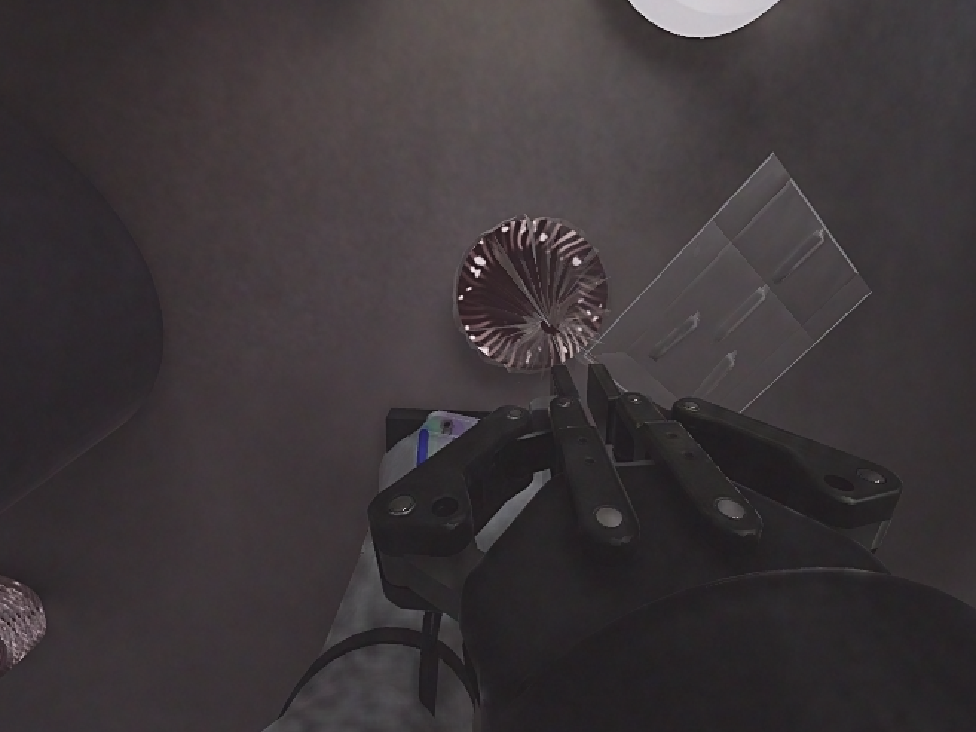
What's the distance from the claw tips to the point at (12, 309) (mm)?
Estimated at 385 millimetres.
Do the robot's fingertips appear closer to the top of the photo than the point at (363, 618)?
Yes.
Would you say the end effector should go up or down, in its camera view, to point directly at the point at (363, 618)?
Shift down.
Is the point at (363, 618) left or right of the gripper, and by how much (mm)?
Maybe 133 millimetres left.
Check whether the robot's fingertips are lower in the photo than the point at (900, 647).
No.
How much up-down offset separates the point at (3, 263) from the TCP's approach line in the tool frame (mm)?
46 millimetres up in the tool frame.
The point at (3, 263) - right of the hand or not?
No.
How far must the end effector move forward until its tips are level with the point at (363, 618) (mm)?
About 18 millimetres, forward only.
